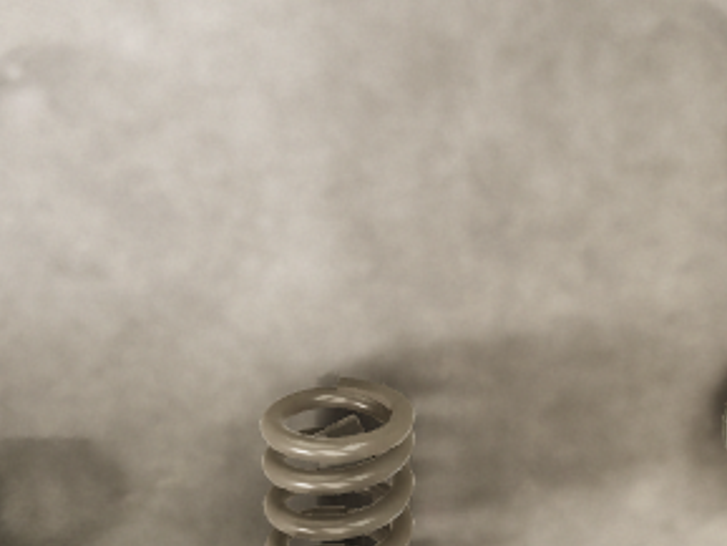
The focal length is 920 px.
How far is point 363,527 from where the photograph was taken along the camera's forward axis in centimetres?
14.8

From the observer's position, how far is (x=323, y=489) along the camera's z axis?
14.5 cm

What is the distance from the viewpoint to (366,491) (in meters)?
0.169

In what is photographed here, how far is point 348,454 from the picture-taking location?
0.469ft
